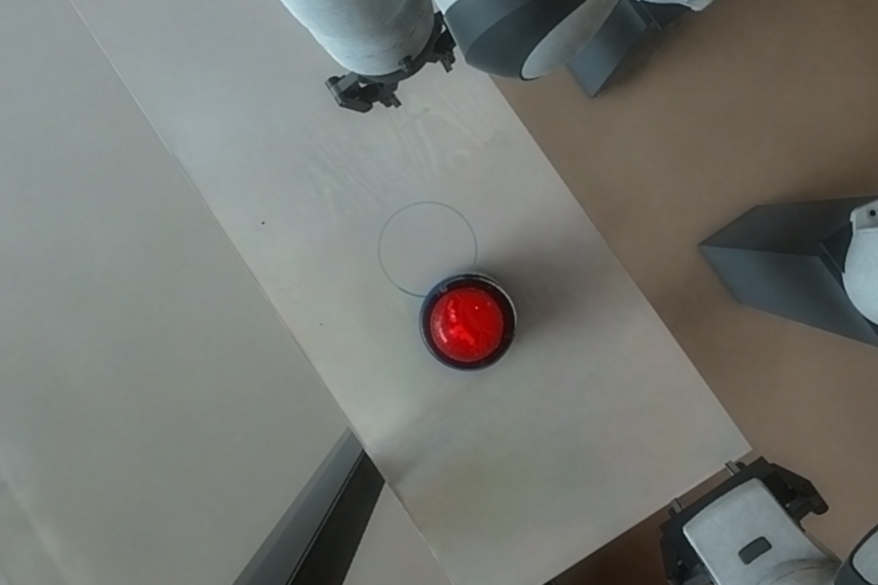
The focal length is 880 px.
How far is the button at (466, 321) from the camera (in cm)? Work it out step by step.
Actual size ≈ 11.1 cm
Edges: (432, 356), (502, 286)
Apparent size = √((502 - 432)² + (356 - 286)²) = 99 px
Depth = focal length · actual size / apparent size = 880 · 11.1 / 99 = 98.7 cm
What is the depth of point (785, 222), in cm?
140.7
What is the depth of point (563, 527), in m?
1.038
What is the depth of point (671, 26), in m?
1.389
